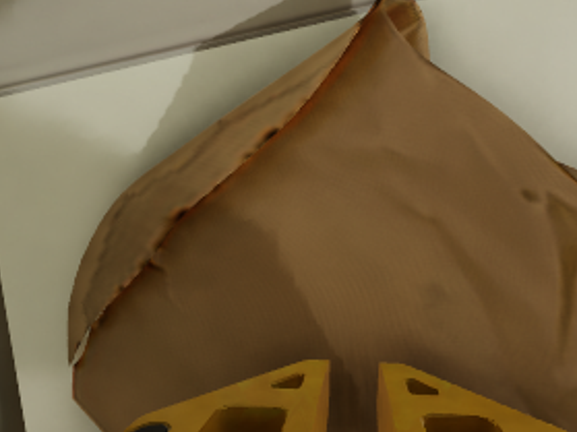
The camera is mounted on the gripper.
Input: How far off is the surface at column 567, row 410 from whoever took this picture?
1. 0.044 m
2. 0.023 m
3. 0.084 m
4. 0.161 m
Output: 3
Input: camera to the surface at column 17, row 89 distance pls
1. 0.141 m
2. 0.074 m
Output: 1
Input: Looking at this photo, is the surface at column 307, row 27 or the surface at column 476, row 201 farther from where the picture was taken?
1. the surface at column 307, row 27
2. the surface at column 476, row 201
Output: 1
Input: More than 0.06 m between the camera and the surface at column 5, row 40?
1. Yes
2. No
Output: 1
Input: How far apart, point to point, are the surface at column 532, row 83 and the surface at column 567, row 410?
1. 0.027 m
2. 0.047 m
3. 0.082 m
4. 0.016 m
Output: 3
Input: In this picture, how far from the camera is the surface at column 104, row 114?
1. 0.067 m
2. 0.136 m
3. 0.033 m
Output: 2
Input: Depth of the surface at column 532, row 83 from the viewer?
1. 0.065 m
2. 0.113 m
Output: 2
